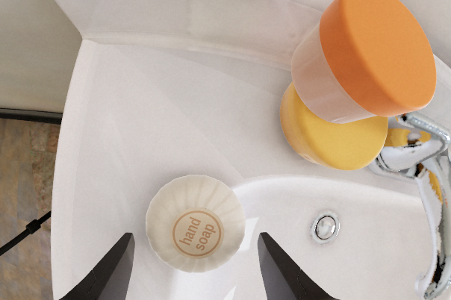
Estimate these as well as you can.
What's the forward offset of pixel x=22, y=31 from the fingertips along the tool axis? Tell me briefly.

Roughly 5.5 inches.

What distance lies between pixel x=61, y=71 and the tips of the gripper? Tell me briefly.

About 14.0 inches straight-line.

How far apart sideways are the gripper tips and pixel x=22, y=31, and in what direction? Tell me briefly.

About 7.3 inches left, I think.

